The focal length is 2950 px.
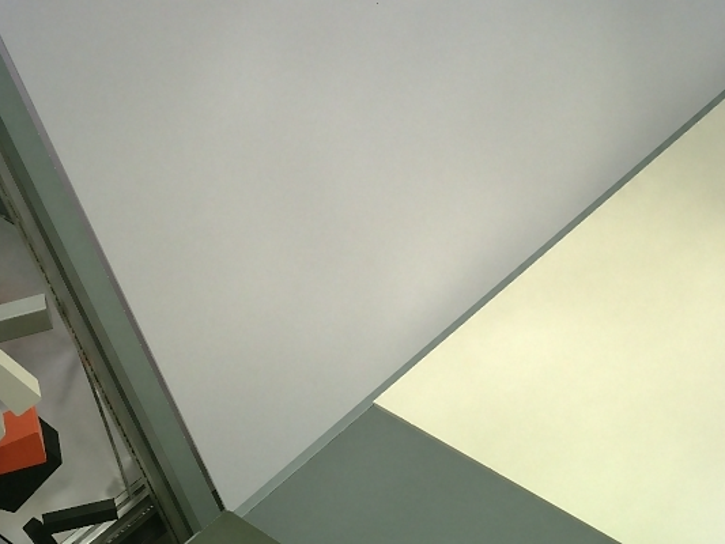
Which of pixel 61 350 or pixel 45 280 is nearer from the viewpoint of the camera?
pixel 45 280

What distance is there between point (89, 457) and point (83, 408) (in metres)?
0.09

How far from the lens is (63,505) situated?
3.37m

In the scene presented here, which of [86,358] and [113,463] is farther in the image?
[113,463]

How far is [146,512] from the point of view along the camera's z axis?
131.99 inches

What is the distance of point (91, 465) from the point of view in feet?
11.19

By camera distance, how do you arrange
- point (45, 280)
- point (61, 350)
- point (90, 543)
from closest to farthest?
point (45, 280) < point (90, 543) < point (61, 350)

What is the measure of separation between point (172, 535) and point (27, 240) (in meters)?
0.45

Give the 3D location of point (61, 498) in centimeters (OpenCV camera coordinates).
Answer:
(-34.5, 26.0, 338.3)

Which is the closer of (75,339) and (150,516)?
(75,339)

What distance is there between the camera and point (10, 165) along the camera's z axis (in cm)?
300.3

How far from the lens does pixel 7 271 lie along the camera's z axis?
12.279ft

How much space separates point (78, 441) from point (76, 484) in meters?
0.07

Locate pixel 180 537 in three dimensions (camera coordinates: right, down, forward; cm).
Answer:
(-20.6, 30.0, 332.6)

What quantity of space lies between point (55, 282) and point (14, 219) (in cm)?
8.3

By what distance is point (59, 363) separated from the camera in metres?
3.57

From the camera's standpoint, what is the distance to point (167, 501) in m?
3.29

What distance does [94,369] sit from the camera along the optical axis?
124.63 inches

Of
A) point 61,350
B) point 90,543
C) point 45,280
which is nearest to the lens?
point 45,280

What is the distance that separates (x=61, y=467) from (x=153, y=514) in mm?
137

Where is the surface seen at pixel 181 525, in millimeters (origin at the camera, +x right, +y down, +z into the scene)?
(-204, 285, 3318)

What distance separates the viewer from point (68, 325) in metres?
3.14

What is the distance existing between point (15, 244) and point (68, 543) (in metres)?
0.58
